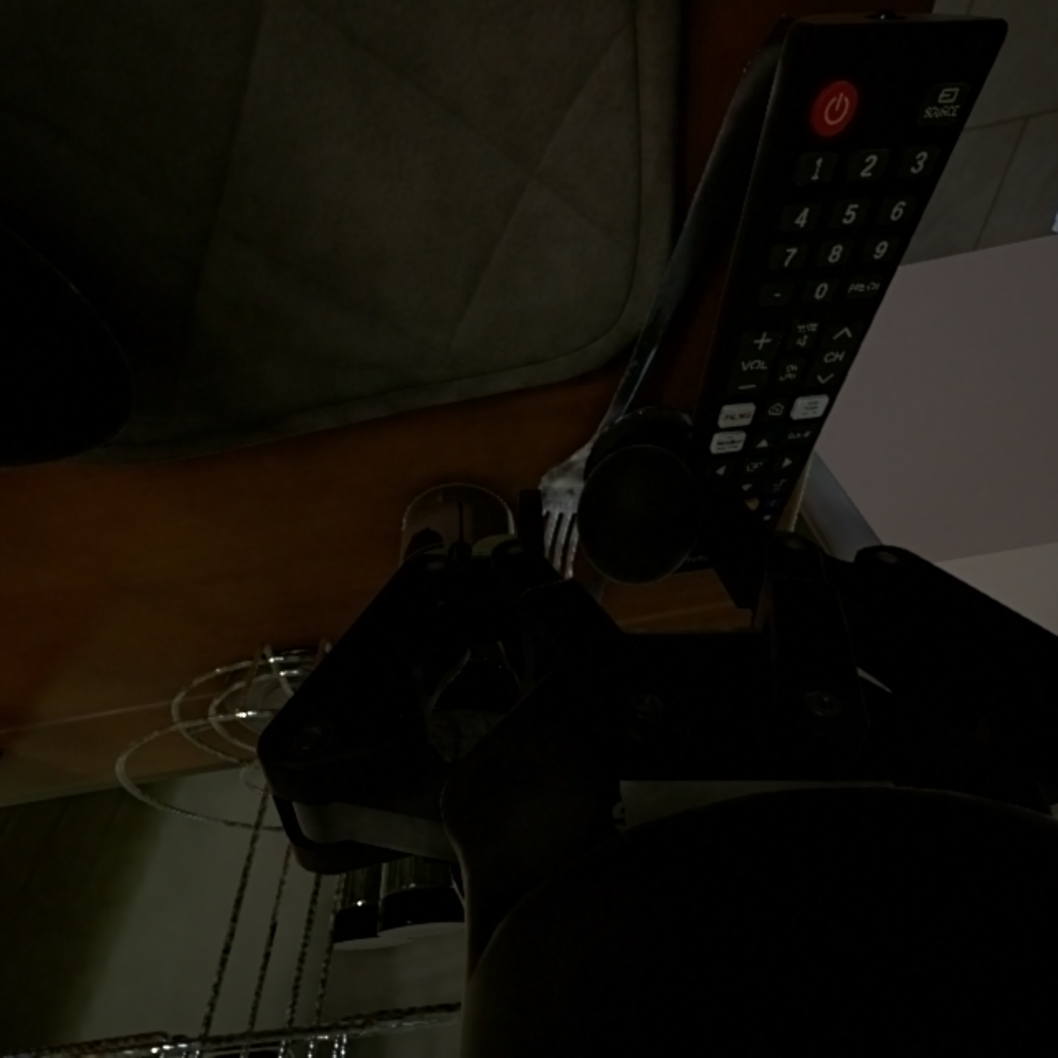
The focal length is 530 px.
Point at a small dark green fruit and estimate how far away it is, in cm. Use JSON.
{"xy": [633, 523], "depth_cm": 15.5}
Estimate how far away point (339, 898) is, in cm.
26.9
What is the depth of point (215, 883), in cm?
34.8
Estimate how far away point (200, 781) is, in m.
0.398
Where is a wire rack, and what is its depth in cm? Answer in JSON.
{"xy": [243, 693], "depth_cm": 21.6}
